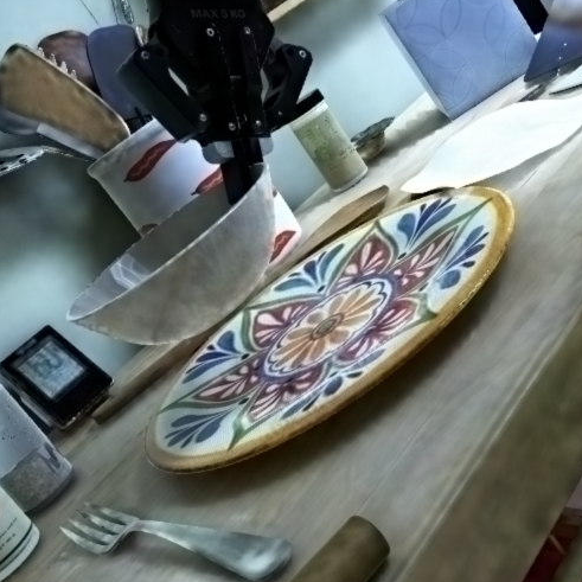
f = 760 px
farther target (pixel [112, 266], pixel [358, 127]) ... Pixel [358, 127].
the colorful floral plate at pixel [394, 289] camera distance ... 0.460 meters.
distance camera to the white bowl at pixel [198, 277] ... 0.379 meters.
